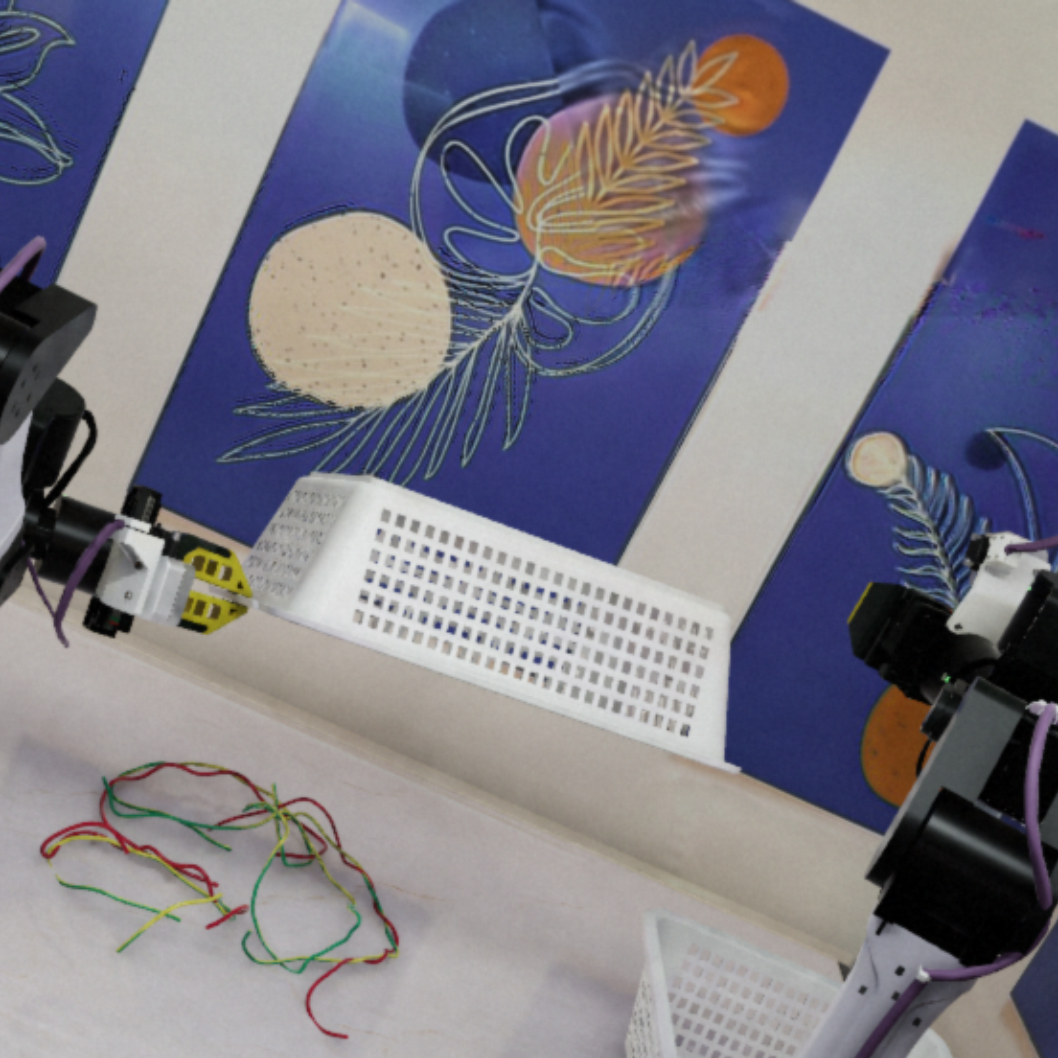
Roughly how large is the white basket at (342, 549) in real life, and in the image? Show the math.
Physical span ≈ 34.1 cm
Edges: (266, 527), (728, 686)
Apparent span = sqrt((728 - 266)^2 + (686 - 527)^2) = 489 px
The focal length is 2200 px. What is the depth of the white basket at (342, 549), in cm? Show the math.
Distance from the camera = focal length * physical span / apparent span = 2200 * 34.1 / 489 = 153.4 cm
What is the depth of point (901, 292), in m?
1.85
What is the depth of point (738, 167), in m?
1.82
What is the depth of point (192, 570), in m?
1.40
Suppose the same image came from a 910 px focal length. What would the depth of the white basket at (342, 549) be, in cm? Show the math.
Distance from the camera = focal length * physical span / apparent span = 910 * 34.1 / 489 = 63.5 cm
